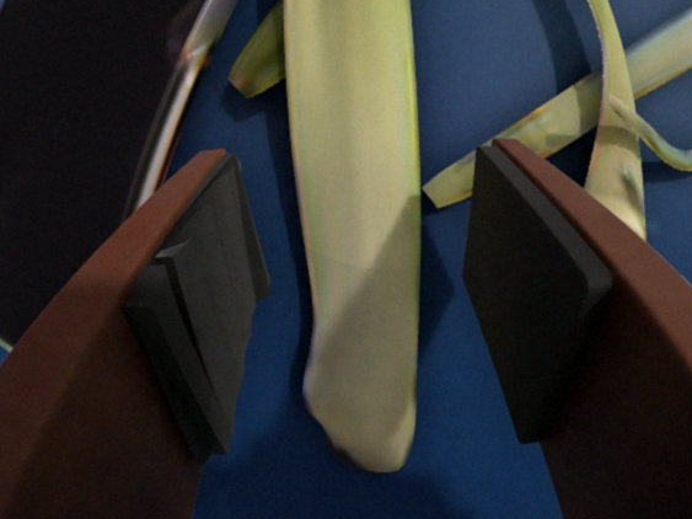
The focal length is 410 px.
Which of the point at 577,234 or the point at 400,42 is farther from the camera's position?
the point at 400,42

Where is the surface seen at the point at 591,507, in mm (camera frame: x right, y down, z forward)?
(24, 24, 29)

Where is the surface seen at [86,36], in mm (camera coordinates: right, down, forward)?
(-59, -51, 70)

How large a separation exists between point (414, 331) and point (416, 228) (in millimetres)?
20

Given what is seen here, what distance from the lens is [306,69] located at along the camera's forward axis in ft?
0.23

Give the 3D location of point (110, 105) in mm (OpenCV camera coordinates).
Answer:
(-50, -32, 71)

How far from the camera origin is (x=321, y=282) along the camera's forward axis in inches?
3.06

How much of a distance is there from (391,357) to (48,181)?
0.08 meters

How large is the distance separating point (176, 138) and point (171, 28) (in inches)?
0.93

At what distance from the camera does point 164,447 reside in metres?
0.04

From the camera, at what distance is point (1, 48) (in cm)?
7.1

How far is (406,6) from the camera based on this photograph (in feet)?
0.22

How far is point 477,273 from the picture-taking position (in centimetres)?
6.2

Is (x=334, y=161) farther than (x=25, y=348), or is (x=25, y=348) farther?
(x=334, y=161)

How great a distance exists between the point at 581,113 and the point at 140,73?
0.307 feet

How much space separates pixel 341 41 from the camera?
0.07 meters

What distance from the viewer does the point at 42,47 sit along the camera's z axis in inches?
2.78

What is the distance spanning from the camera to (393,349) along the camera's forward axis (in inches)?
3.05

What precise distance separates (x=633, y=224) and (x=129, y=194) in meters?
0.10

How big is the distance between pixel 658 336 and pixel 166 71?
8.7 cm

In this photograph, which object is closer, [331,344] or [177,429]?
[177,429]
